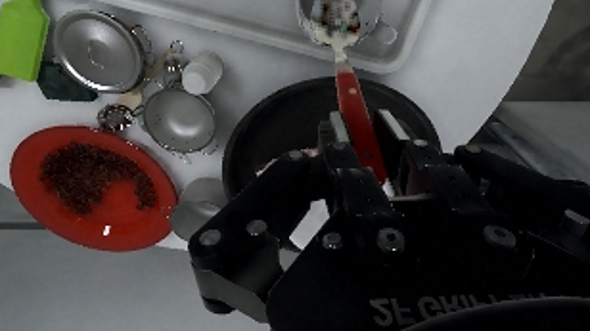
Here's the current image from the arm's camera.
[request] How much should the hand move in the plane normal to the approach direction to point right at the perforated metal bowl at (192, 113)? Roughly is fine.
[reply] Go 18 cm to the left and 10 cm down.
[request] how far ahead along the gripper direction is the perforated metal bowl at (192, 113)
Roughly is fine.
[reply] Still 26 cm.
